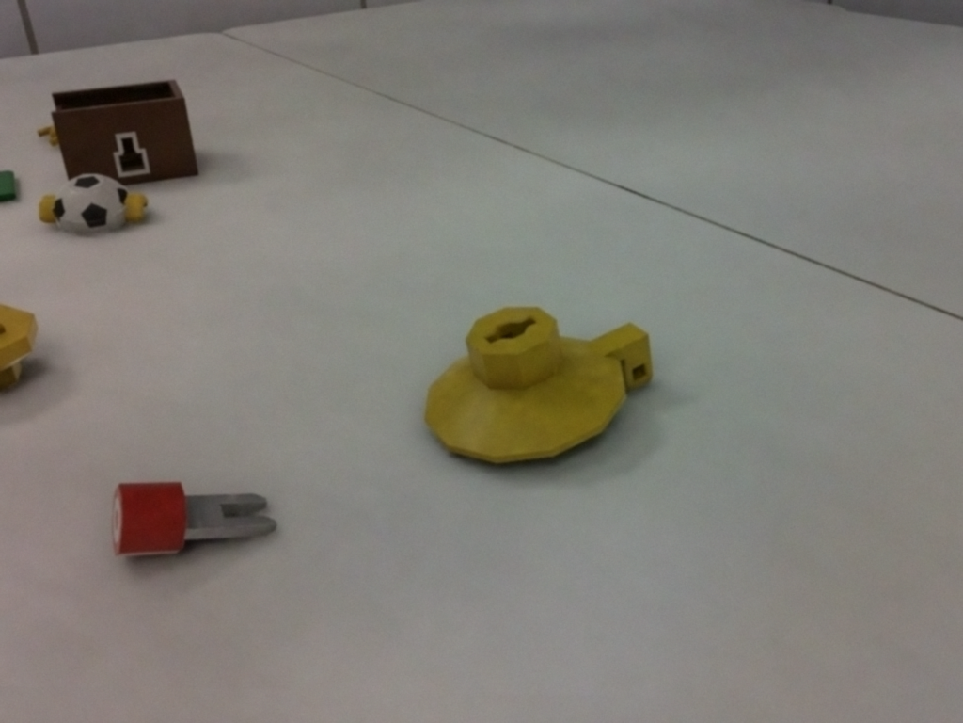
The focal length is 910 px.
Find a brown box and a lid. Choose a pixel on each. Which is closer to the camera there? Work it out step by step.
Brown box: at (156, 119), depth ≈ 57.2 cm
Lid: at (567, 402), depth ≈ 30.9 cm
Comparison: 30.9 < 57.2
Answer: lid
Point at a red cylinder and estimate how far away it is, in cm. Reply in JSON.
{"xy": [153, 522], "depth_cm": 26.4}
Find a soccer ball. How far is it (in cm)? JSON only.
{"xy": [113, 208], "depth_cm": 51.2}
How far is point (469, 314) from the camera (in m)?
0.412
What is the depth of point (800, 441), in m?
0.319
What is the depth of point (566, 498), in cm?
29.6
